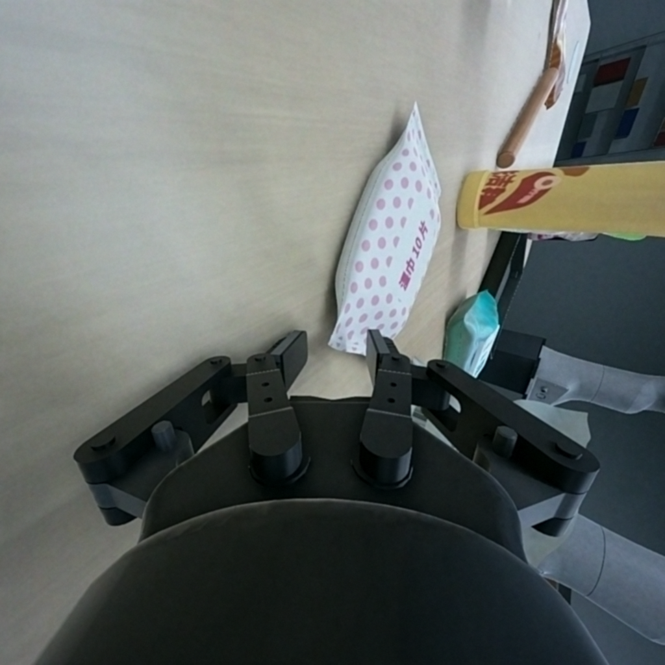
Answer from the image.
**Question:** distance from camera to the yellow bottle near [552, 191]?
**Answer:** About 24.8 centimeters

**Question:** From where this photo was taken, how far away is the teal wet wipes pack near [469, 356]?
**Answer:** About 40.0 centimeters

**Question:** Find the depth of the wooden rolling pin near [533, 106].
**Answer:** About 38.5 centimeters

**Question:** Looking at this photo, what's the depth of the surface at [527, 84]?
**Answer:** About 38.8 centimeters

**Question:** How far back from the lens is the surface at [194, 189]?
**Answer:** About 9.6 centimeters

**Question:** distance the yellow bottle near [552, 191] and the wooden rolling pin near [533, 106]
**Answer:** About 26.6 centimeters

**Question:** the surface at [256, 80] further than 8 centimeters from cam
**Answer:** Yes

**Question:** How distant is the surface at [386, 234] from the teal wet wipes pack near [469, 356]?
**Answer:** About 31.9 centimeters

